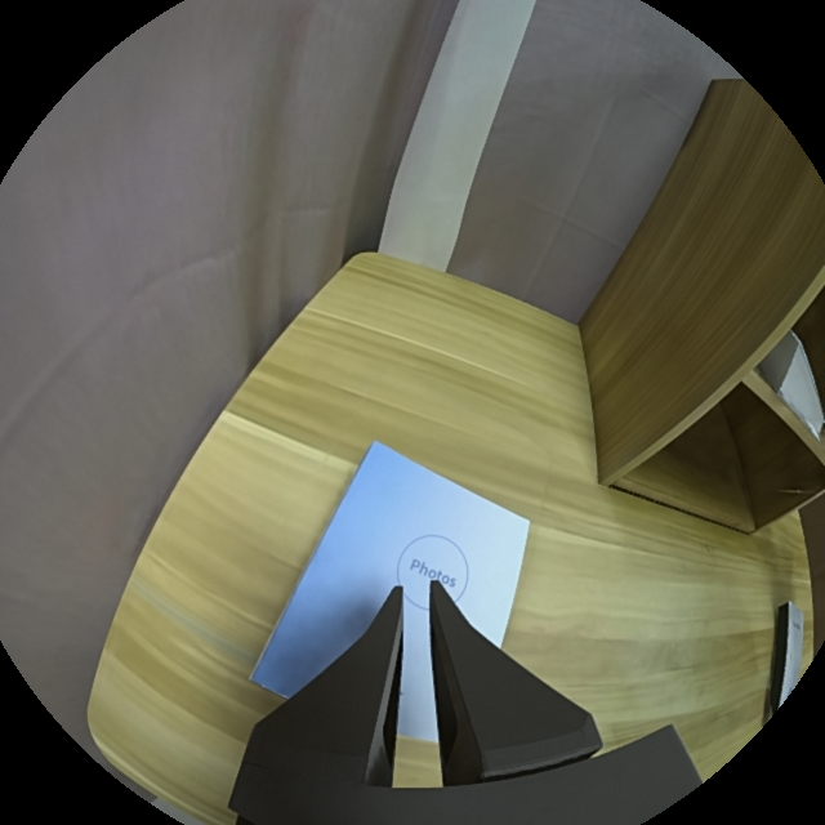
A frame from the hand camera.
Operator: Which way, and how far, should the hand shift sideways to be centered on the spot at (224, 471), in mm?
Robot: Left 135 mm.
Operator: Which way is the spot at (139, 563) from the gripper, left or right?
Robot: Left.
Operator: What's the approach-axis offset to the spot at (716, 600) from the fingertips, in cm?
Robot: Around 6.2 cm.
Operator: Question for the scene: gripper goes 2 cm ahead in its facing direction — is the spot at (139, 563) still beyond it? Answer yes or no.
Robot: Yes.
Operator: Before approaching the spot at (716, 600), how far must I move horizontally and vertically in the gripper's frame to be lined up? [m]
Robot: Right 0.332 m, then down 0.161 m.
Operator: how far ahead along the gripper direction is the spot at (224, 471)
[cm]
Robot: Around 10.3 cm.
